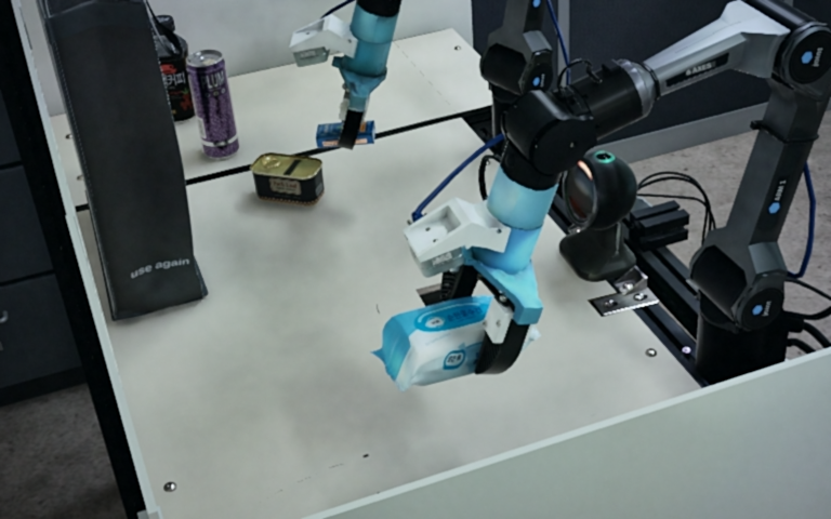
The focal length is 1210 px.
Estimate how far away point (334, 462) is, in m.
1.286
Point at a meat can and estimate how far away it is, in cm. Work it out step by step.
Location: (305, 182)
Edges: (252, 174), (323, 183)
Apparent size = √((323 - 252)² + (183 - 174)²) = 72 px
True size ≈ 10.0 cm
Distance = focal length × true size / apparent size = 1210 × 10.0 / 72 = 168.1 cm
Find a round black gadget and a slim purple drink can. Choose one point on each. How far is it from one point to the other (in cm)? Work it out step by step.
Round black gadget: pixel (603, 177), depth ≈ 144.9 cm
Slim purple drink can: pixel (224, 140), depth ≈ 181.4 cm
Gap in the image plane ≈ 51.6 cm
Depth gap = 181.4 - 144.9 = 36.5 cm
Distance = √(gap in the image plane² + depth gap²) = √(51.6² + 36.5²) = 63.2 cm
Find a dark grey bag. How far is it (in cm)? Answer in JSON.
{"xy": [122, 114], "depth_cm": 139.6}
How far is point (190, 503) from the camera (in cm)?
125.2
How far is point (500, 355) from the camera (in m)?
1.150
